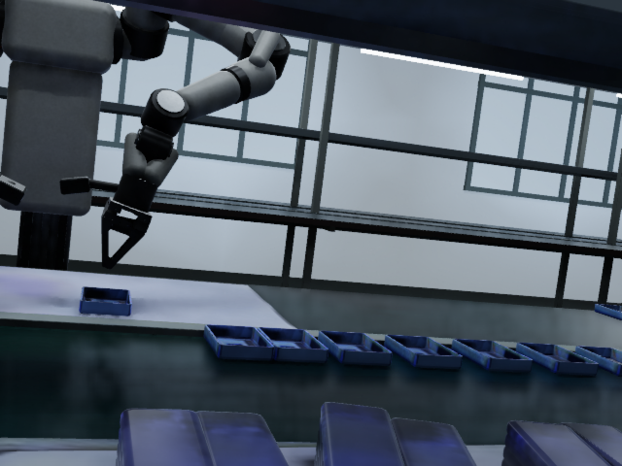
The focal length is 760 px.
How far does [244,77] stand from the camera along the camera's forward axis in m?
1.307

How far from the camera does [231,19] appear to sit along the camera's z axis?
98.1 centimetres

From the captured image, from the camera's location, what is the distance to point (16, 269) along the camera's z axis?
4.456ft

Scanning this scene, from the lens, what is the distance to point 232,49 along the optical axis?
141.5 centimetres

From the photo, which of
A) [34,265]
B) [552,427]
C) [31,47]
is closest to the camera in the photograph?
[552,427]

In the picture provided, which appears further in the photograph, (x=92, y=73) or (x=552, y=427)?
(x=92, y=73)

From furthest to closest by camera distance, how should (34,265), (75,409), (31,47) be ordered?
(34,265) > (31,47) > (75,409)

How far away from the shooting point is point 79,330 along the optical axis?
1.003m

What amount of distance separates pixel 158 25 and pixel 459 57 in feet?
2.161

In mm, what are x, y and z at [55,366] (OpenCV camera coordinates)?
(-279, 146, 833)

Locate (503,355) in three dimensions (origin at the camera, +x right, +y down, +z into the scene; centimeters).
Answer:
(28.8, 18.4, 113.9)

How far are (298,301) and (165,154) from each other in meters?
0.389

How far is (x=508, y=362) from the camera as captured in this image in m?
1.060

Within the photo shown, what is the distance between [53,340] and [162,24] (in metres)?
0.760

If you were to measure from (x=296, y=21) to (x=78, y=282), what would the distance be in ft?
1.985

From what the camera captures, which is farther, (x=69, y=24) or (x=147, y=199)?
(x=69, y=24)

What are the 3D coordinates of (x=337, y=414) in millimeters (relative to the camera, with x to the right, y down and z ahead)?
(21, 140, 587)

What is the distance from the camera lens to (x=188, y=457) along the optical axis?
47.0 centimetres

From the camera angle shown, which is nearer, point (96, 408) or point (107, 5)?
point (96, 408)

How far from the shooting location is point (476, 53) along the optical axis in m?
1.077

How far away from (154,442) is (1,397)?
299 mm

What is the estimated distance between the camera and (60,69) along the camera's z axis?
1.440m

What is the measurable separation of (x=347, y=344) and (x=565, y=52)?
516mm
